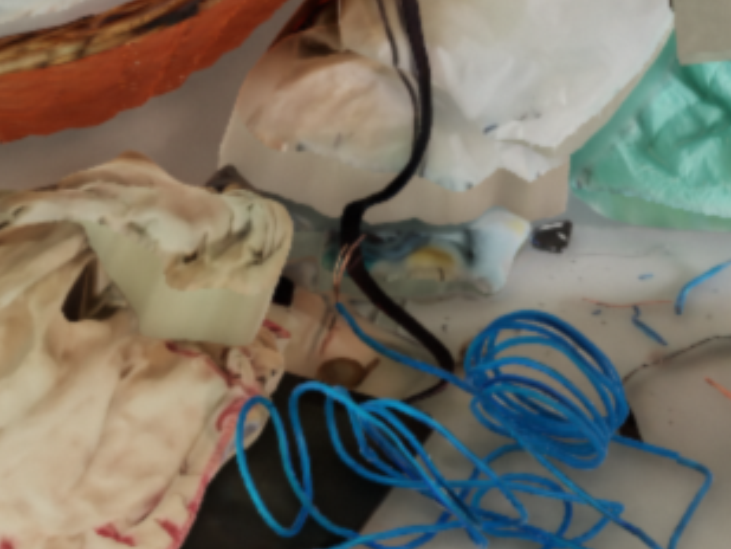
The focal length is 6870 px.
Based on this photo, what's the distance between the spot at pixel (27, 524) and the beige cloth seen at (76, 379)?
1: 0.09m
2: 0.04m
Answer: 1
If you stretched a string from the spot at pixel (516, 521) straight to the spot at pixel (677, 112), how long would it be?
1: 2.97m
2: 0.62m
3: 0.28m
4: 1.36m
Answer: 3
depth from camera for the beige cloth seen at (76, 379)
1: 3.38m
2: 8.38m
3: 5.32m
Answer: 1
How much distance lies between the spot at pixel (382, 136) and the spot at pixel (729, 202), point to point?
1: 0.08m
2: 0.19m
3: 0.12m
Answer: 2
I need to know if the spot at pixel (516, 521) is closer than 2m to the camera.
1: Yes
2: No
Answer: 2
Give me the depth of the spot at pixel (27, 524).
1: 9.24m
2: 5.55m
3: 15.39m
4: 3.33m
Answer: 4
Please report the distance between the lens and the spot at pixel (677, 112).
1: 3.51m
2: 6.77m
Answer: 1
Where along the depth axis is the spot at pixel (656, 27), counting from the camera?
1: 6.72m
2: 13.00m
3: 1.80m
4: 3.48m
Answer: 4
